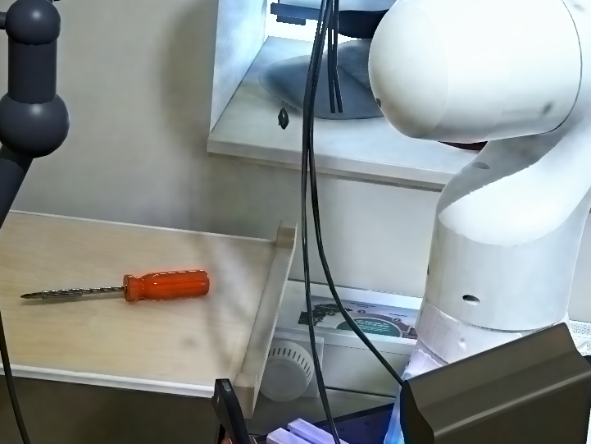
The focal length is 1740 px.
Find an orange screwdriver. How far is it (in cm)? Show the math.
Location: (189, 283)
Edge pixels: (20, 296), (209, 282)
Apparent span = √((209 - 20)² + (296 - 282)²) = 190 px
Actual span ≈ 19.0 cm
Depth = focal length × actual span / apparent span = 1740 × 19.0 / 190 = 174.0 cm
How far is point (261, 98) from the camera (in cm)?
213.9
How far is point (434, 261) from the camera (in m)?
1.29
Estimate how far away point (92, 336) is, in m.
1.70
